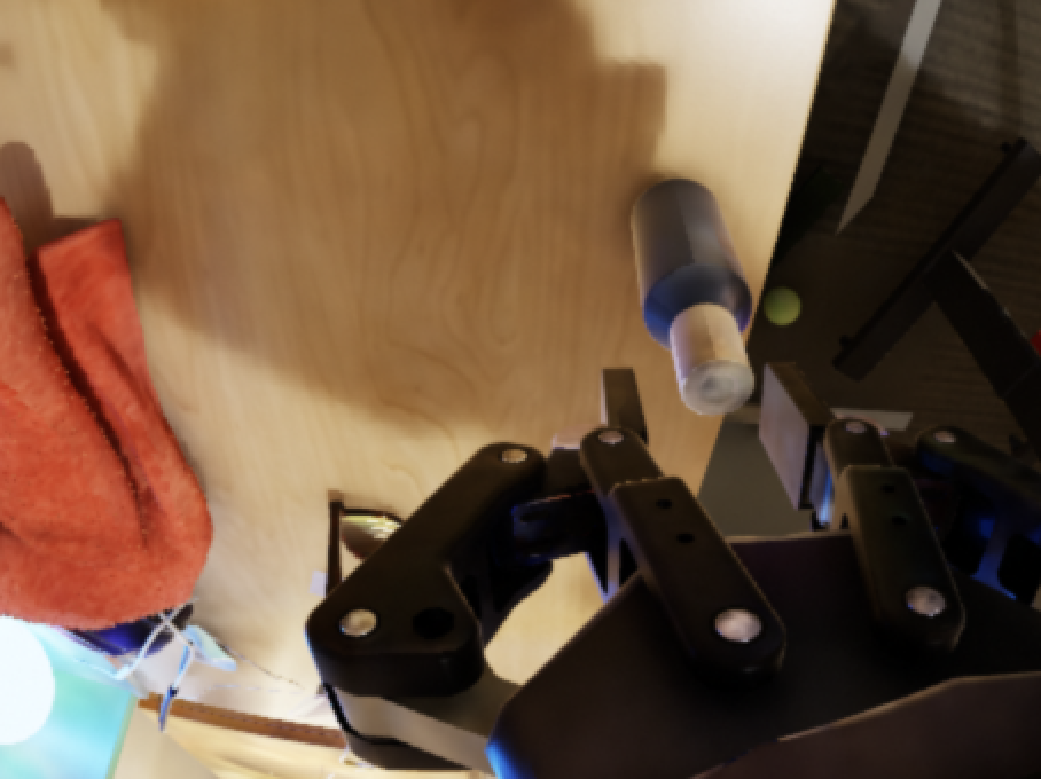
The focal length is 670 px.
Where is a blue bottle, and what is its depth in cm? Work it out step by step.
Location: (682, 273)
Opposite edges: (642, 303), (749, 289)
Size in the image = √((749 − 642)² + (303 − 289)²) = 108 px
True size ≈ 3.4 cm
Distance from the camera = focal length × true size / size in the image = 670 × 3.4 / 108 = 21.1 cm
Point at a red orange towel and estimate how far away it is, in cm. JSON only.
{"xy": [37, 509], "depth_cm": 24.6}
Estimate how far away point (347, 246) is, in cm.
26.6
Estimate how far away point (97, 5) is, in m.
0.18
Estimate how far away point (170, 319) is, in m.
0.29
